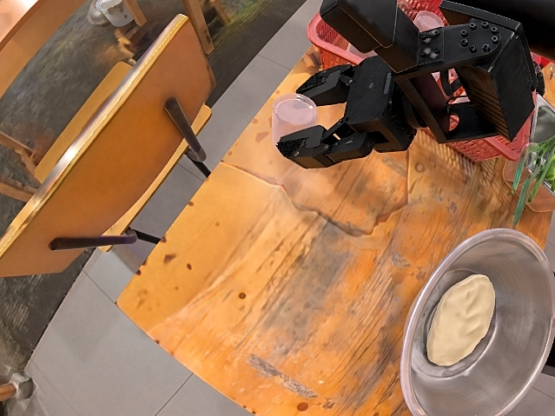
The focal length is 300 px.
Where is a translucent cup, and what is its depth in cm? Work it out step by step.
Position in the image: (284, 112)
Opposite edges: (275, 99), (298, 130)
Apparent size = √((298 − 275)² + (130 − 99)²) = 39 px
Actual size ≈ 4.6 cm
Depth = focal length × actual size / apparent size = 300 × 4.6 / 39 = 35.4 cm
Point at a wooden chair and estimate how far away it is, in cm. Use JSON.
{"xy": [98, 183], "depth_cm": 31.2}
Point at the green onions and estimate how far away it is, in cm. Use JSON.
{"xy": [546, 144], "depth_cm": 29.2}
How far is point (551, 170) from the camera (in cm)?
27.3
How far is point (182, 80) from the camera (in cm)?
38.0
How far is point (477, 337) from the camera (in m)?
0.287
